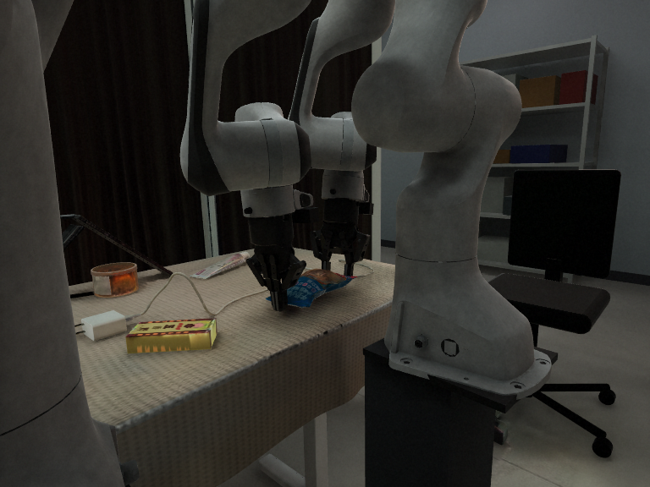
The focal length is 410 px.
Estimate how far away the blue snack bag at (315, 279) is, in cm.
86.2
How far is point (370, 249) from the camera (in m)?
1.670
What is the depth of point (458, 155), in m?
0.539
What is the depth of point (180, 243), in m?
1.507
